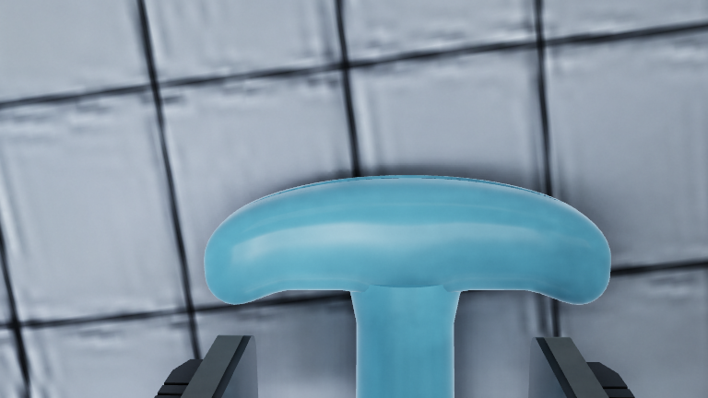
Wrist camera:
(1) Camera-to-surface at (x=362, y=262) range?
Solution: about 0.145 m
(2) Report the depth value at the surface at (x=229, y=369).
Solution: about 0.135 m
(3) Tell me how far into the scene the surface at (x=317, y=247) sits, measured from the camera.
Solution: about 0.145 m
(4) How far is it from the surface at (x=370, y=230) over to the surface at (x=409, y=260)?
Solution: about 0.009 m
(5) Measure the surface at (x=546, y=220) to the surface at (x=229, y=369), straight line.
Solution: about 0.063 m
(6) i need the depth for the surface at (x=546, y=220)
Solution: about 0.144 m
